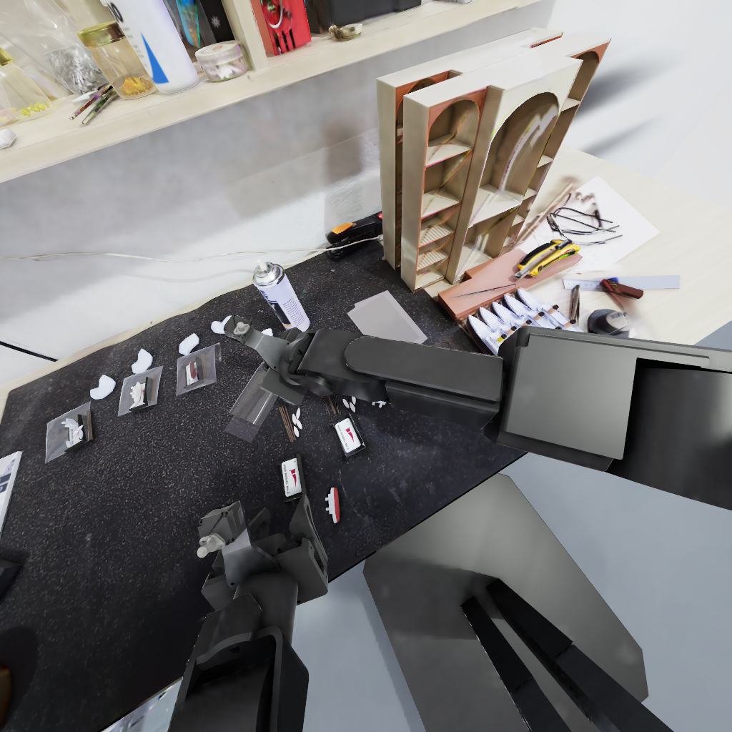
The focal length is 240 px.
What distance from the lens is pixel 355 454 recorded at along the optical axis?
1.265ft

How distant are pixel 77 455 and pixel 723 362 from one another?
2.776 feet

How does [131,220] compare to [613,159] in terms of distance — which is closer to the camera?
[131,220]

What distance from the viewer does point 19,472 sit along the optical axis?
1.433 feet

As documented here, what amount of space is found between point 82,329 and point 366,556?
77.9 cm

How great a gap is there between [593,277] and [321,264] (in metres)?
0.61

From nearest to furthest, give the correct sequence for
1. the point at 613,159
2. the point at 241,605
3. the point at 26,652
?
the point at 241,605
the point at 26,652
the point at 613,159

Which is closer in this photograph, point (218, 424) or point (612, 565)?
point (218, 424)

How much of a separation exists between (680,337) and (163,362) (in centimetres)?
100.5

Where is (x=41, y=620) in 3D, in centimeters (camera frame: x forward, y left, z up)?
(33.1, 45.4, -35.7)

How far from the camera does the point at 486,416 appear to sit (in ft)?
0.69

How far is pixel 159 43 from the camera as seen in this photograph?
0.24m

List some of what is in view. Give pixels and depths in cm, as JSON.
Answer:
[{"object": "white glue bottle", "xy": [160, 40], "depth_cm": 23.6}, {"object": "clear plastic bag", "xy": [145, 382], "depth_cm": 47.6}, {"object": "beige building model", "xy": [462, 147], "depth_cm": 33.4}, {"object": "round jar", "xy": [231, 53], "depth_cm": 25.5}]

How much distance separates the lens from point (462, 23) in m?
0.32

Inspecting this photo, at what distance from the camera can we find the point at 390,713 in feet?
2.60

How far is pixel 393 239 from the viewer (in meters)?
0.50

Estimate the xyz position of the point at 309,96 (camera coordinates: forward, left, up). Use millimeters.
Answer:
(437, 104, 498)

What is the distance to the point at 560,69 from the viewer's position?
11.01 inches
